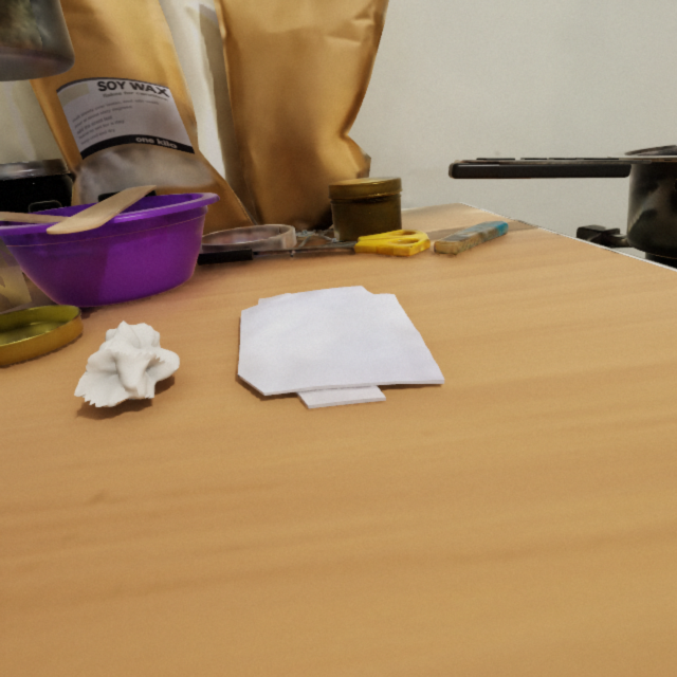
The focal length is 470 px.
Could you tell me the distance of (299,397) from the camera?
169mm

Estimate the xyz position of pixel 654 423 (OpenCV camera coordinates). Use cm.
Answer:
(9.2, 2.5, 13.6)

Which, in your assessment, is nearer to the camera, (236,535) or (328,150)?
(236,535)

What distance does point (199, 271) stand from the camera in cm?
37.9

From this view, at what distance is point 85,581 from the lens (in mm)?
104

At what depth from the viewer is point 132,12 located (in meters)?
0.465

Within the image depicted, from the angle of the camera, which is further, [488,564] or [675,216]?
[675,216]

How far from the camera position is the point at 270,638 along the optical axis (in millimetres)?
87

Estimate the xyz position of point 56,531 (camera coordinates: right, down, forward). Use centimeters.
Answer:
(-7.2, 4.9, 11.9)

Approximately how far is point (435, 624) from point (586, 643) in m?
0.026

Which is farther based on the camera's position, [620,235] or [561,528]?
[620,235]

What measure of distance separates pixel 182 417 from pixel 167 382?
3.3 cm

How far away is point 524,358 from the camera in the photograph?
18.2 centimetres

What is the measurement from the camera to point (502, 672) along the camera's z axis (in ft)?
0.256

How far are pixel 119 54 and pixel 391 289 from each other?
0.379 m

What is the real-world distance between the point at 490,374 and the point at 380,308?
0.084 metres

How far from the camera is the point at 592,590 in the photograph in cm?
9.0
